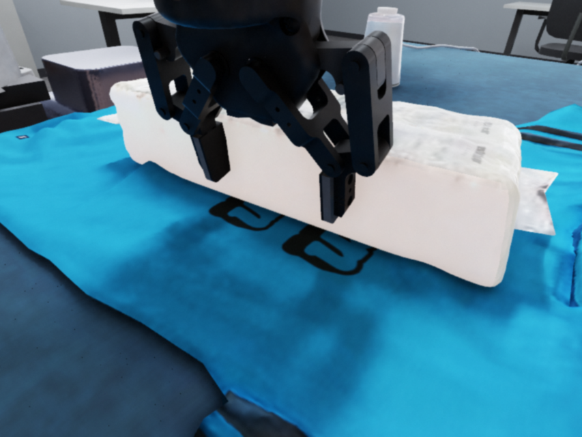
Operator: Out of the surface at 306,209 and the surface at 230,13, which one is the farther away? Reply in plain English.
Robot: Of the surface at 306,209 and the surface at 230,13, the more remote from the camera is the surface at 306,209.
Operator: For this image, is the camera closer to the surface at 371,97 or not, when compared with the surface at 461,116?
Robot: Yes
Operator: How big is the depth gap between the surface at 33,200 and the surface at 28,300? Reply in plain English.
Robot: Along the optical axis, the surface at 33,200 lies beyond the surface at 28,300 by 2.9 inches.
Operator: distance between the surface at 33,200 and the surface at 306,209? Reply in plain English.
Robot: The surface at 33,200 and the surface at 306,209 sit about 8.0 inches from each other.
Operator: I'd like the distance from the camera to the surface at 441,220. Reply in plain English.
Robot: Along the camera's viewing axis, the surface at 441,220 is 7.8 inches out.
